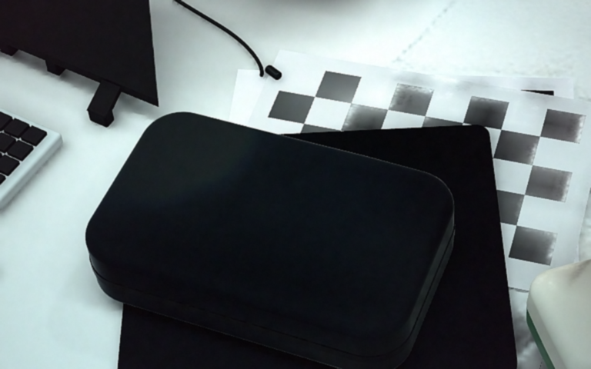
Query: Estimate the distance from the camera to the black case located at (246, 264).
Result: 41.0 in
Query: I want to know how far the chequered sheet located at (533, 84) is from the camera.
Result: 48.5 in
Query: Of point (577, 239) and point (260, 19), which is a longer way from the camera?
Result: Point (260, 19)
